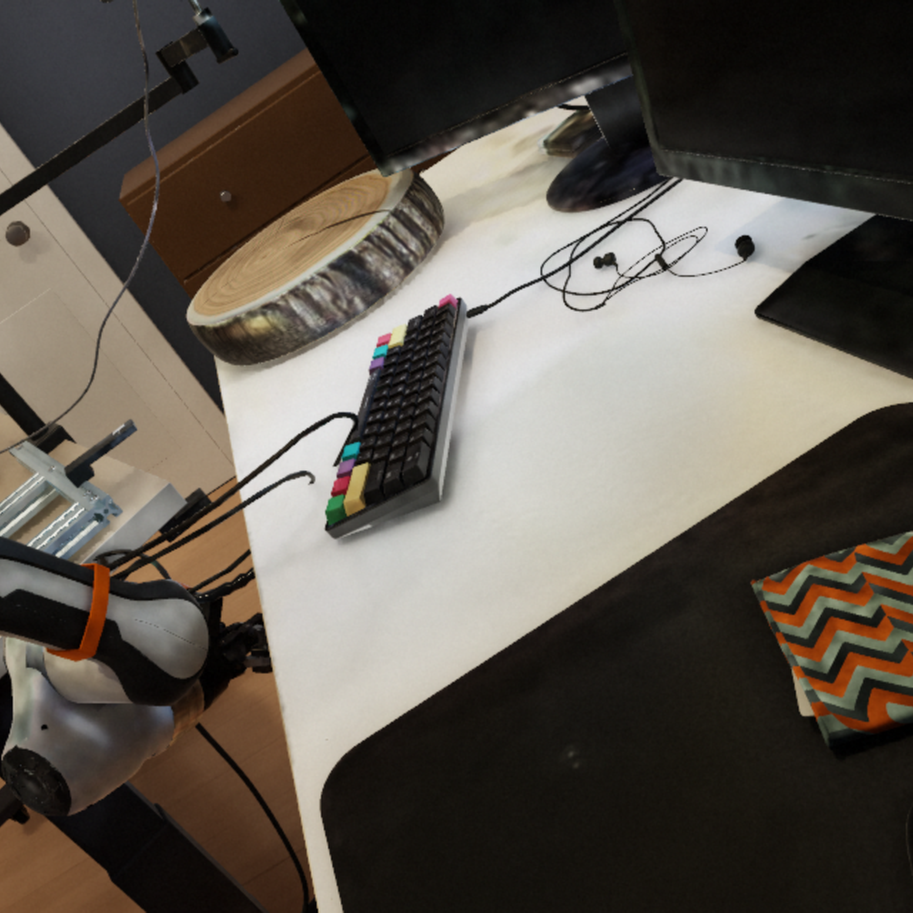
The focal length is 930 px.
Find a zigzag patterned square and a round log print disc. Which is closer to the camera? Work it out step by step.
Zigzag patterned square: pixel (855, 604), depth ≈ 42.3 cm
Round log print disc: pixel (258, 284), depth ≈ 114.9 cm
Compare the depths: 42.3 < 114.9
Answer: zigzag patterned square
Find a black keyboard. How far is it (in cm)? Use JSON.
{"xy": [384, 450], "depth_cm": 75.3}
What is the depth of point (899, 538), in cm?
44.0
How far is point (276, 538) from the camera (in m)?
0.807
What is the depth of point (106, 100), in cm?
238.4
